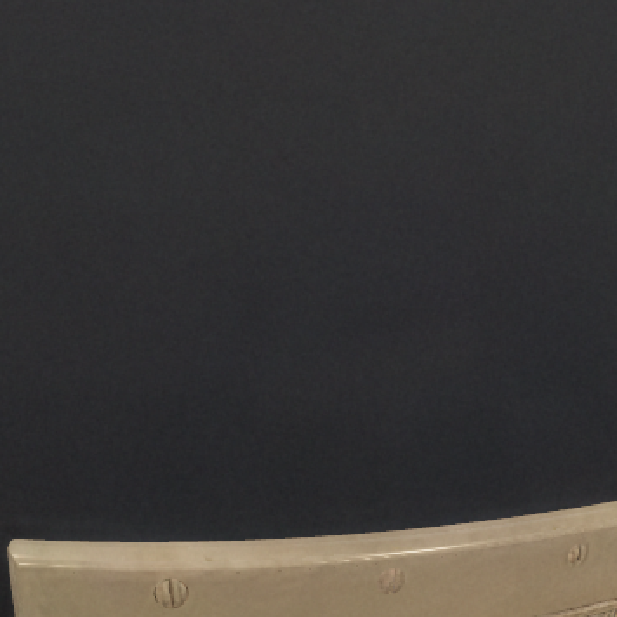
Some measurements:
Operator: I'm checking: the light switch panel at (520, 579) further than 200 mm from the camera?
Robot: no
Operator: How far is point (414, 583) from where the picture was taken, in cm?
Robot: That's 13.0 cm.
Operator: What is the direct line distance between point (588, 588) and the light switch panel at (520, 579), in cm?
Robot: Close to 2.1 cm.
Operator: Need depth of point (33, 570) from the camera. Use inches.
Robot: About 4.6 in.
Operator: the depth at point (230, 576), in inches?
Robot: Approximately 4.8 in.
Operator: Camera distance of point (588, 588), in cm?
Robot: Depth: 13.8 cm.
